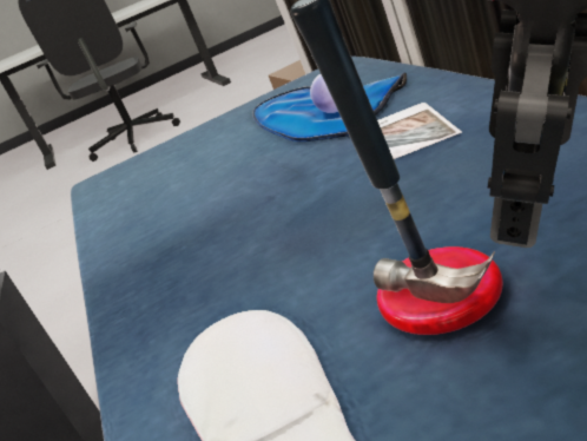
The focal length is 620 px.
Is the white shoe insole at (258, 438) more in the foreground than the white picture card at (434, 127)? yes
If I'm looking through this camera, how far away is the point at (403, 420)? 39.6 cm
The point at (403, 218) is how far from the camera? 42.3 cm
distance from camera to the point at (468, 258)? 48.9 cm
